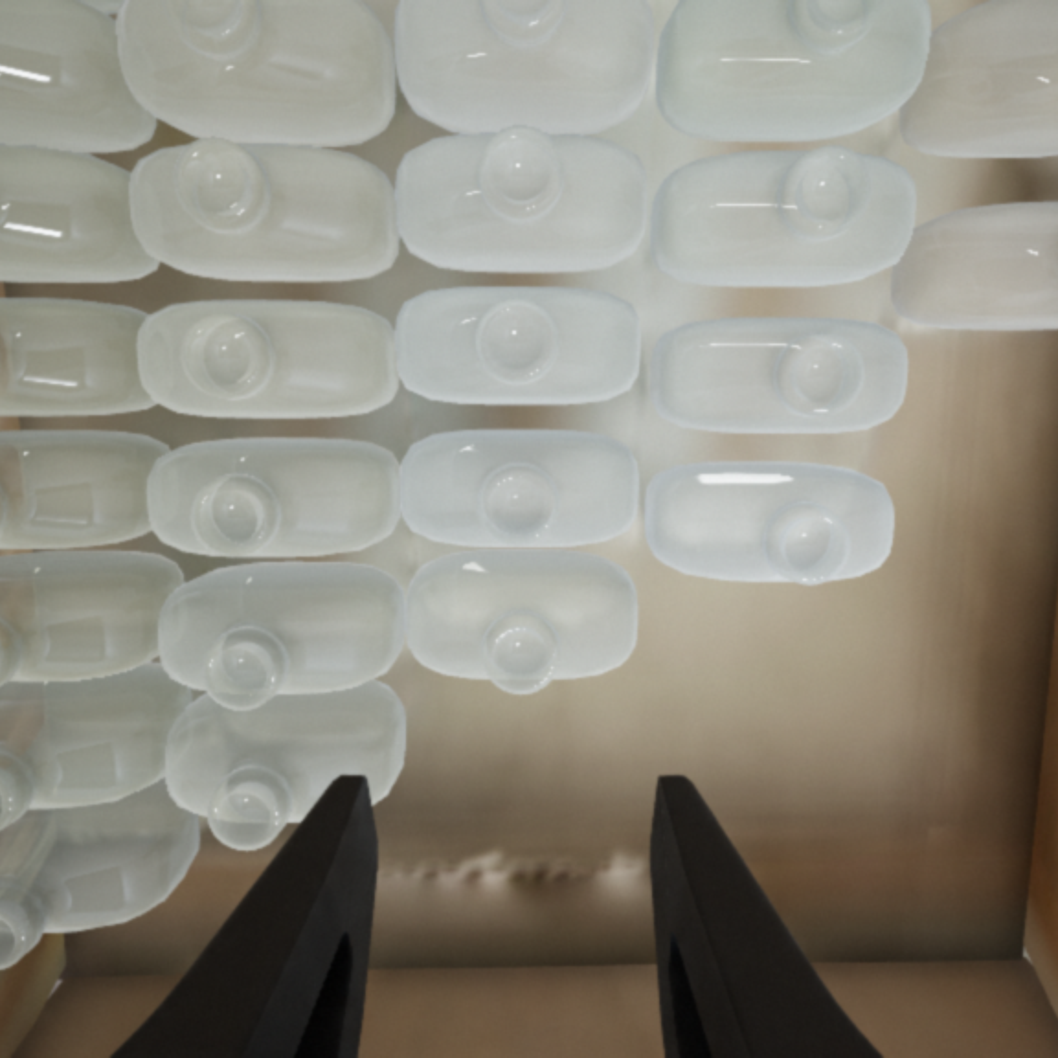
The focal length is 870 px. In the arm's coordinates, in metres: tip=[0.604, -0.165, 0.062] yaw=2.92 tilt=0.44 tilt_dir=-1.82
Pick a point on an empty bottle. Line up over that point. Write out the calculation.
Empty bottle: pixel (22, 491)
Where the gripper would land: (517, 678)
Gap right in the image ≈ -0.074 m
Gap up in the image ≈ 0.031 m
Image right, in the arm's axes = (cos(yaw), sin(yaw)) = (cos(2.92), sin(2.92)) = (-0.976, 0.220)
Image up, in the arm's axes = (-sin(yaw), cos(yaw)) = (-0.220, -0.976)
Move = gap right × image right + gap up × image up = -0.074 × (-0.976, 0.220) + 0.031 × (-0.220, -0.976) = (0.065, -0.047) m
Goal = tip + move = (0.604, -0.165) + (0.065, -0.047) = (0.669, -0.212) m
Distance to move = √(0.065² + (-0.047)²) = 0.080 m
Lined up before the move (within 0.02 m)? 0.080 ≥ 0.02, so no
